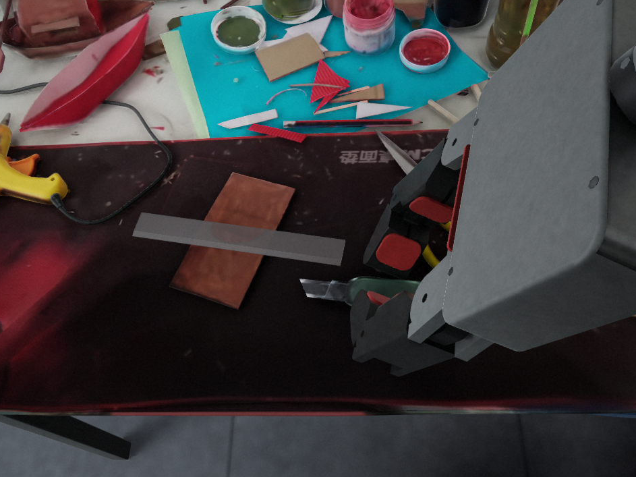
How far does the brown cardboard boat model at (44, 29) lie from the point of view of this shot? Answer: ~65.7cm
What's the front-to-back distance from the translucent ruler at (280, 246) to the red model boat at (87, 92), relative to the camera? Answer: ~9.1cm
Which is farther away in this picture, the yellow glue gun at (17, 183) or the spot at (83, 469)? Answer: the spot at (83, 469)
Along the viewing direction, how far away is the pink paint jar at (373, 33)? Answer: ~63.9cm
